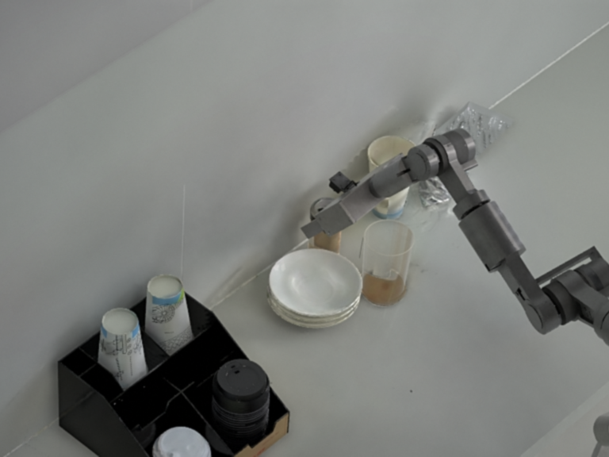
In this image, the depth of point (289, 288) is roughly 439 centimetres.
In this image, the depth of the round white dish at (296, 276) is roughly 441 centimetres.
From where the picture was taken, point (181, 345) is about 419 centimetres away.
